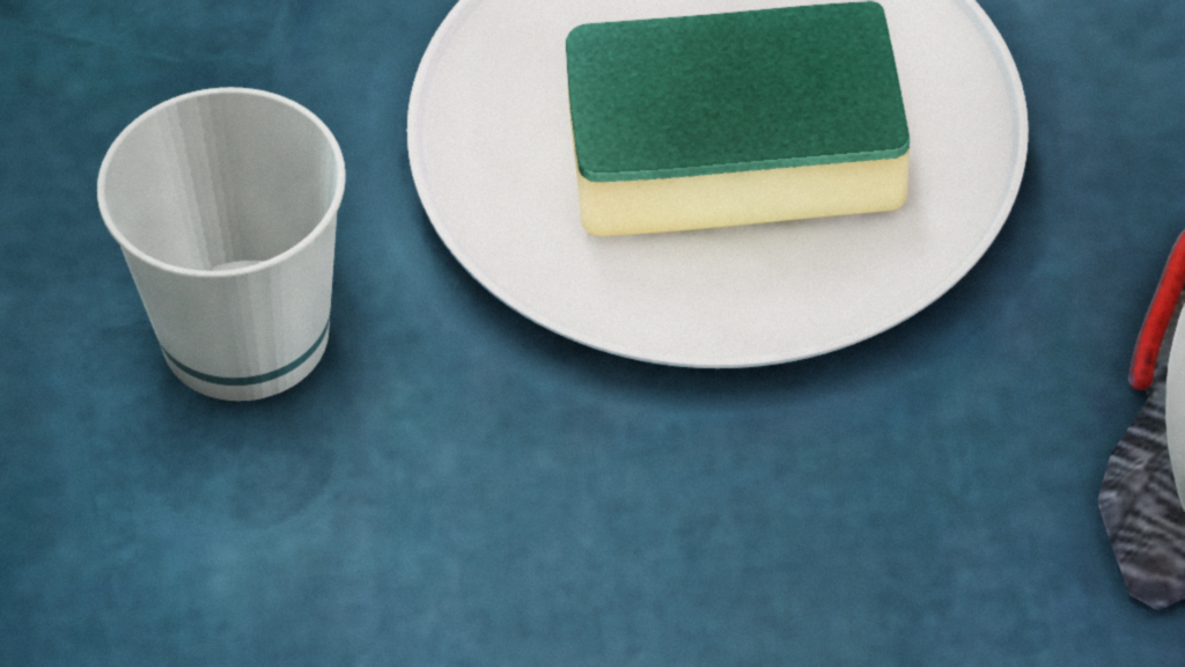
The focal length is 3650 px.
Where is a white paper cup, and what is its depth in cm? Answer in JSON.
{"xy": [247, 217], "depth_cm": 115.3}
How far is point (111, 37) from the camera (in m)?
1.23
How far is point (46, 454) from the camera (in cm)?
112.7
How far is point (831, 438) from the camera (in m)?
1.12
